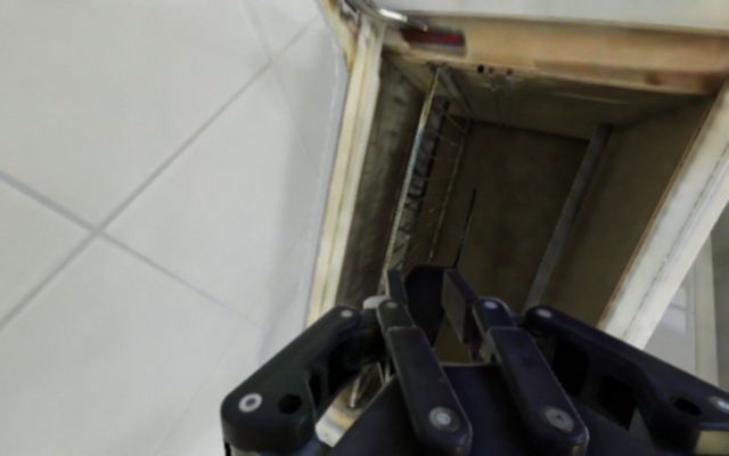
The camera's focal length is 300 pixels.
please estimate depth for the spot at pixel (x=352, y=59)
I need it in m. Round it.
0.16 m, roughly.
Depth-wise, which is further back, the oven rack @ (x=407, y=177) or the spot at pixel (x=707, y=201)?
the oven rack @ (x=407, y=177)
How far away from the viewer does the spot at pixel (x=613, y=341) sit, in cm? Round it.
I'd estimate 10 cm.
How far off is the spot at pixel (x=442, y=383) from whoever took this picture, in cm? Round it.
8 cm.
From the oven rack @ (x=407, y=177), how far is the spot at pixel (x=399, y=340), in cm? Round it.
That's roughly 11 cm.
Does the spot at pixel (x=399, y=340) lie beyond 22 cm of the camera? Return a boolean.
false
